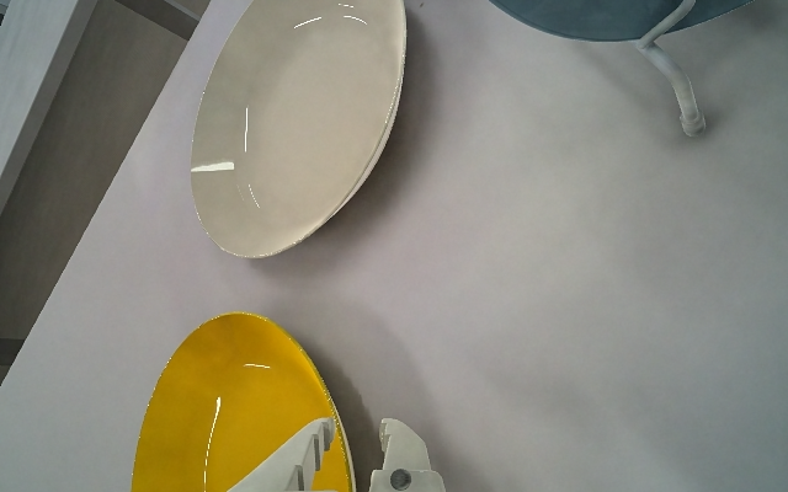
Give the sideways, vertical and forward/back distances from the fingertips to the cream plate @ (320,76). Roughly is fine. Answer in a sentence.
That's 4 cm to the left, 16 cm up and 16 cm forward.
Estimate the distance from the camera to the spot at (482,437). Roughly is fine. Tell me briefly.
20 cm or so.
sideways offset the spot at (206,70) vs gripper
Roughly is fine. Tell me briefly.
17 cm to the left, more or less.
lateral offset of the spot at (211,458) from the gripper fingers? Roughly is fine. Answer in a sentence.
That's 11 cm to the left.
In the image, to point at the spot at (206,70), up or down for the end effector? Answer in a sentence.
It has to go up to point at the spot at (206,70).
